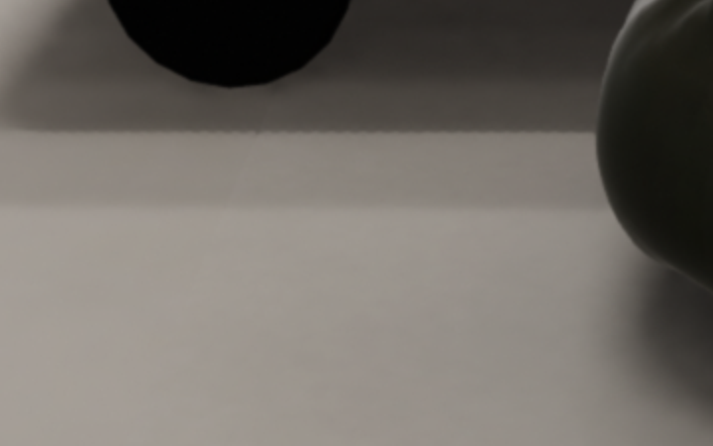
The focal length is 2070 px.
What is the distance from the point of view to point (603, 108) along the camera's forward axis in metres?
0.700

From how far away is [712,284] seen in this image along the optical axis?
66.5cm

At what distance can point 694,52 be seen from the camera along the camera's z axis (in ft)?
2.184

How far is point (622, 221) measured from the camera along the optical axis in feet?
2.290
